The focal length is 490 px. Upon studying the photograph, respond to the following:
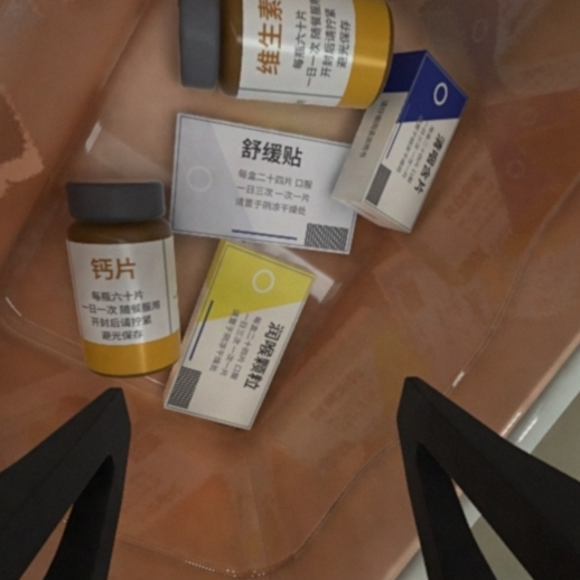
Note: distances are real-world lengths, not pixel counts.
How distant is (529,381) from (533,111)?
145 mm

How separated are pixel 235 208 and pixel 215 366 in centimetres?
9.5

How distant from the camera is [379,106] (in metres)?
0.27

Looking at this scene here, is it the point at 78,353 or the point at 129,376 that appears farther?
the point at 78,353

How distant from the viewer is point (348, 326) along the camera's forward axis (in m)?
0.30

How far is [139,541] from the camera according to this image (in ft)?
0.68

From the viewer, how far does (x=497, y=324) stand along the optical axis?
20.3cm

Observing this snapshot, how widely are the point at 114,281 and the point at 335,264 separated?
14.1 centimetres

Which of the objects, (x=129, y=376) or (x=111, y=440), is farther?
(x=129, y=376)

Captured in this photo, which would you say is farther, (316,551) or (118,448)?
(316,551)

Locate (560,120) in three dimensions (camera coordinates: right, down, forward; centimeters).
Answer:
(12.6, -7.8, 23.4)

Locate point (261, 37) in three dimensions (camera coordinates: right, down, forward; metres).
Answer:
(-0.013, -0.113, 0.233)

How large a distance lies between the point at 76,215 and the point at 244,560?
18.9 centimetres

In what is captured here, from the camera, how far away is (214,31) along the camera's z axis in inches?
9.07

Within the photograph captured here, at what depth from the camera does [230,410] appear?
30.6cm

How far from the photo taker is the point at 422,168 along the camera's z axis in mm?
282

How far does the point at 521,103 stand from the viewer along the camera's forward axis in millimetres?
258
